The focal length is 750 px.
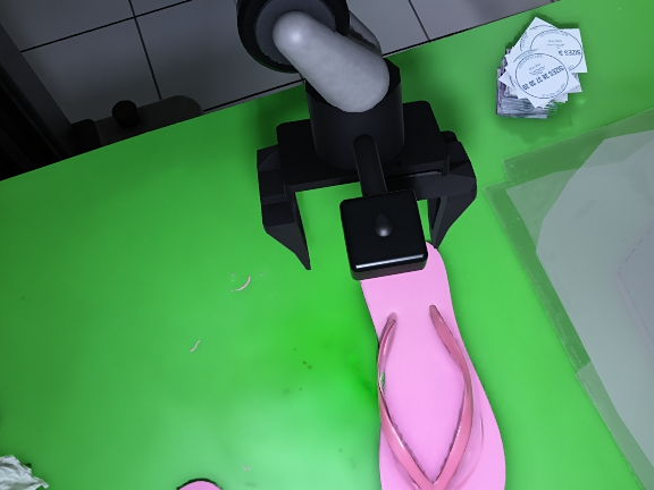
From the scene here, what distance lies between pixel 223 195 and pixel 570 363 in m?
0.325

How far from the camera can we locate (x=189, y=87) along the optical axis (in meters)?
1.480

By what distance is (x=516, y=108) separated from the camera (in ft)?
2.198

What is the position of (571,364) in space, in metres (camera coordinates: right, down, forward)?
(0.194, 0.095, 0.590)

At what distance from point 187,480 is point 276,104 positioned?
339mm

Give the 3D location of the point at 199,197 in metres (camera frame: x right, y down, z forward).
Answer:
(-0.113, -0.042, 0.664)

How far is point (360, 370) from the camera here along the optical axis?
1.961ft

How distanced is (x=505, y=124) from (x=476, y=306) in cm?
17.7

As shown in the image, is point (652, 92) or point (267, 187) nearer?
point (267, 187)

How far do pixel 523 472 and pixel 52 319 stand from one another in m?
0.398

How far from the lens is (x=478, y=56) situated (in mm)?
706

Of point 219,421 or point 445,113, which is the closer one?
point 219,421

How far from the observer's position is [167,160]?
0.680 m

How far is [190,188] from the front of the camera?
2.192ft

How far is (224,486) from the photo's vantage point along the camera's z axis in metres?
0.570

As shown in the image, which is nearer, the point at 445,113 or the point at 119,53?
the point at 445,113

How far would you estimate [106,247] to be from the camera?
65.1 cm
